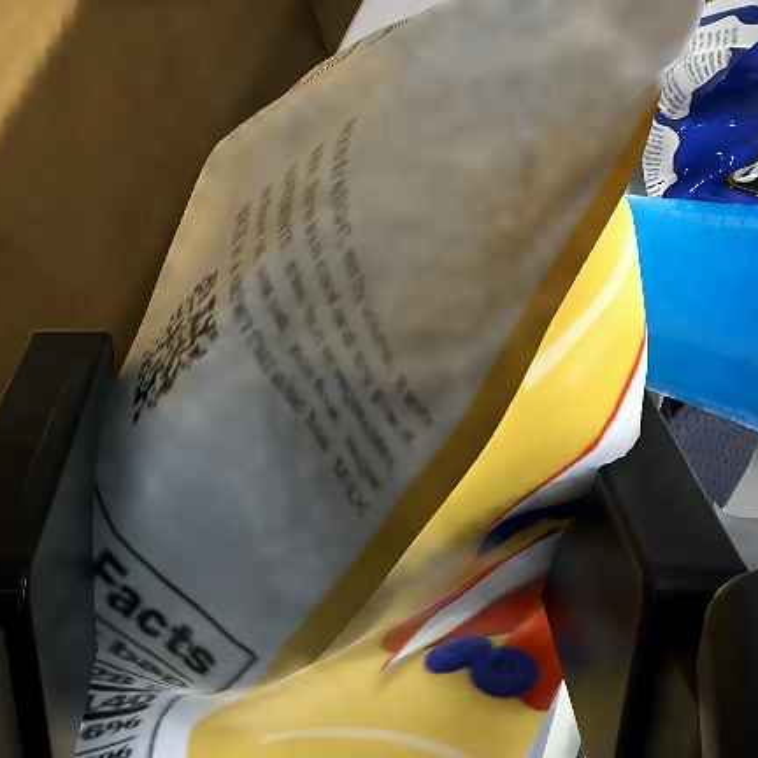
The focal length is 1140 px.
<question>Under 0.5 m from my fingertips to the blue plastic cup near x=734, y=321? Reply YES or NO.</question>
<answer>YES</answer>
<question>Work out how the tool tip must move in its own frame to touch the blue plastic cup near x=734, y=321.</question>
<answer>right by 0.134 m; down by 0.095 m; forward by 0.228 m</answer>
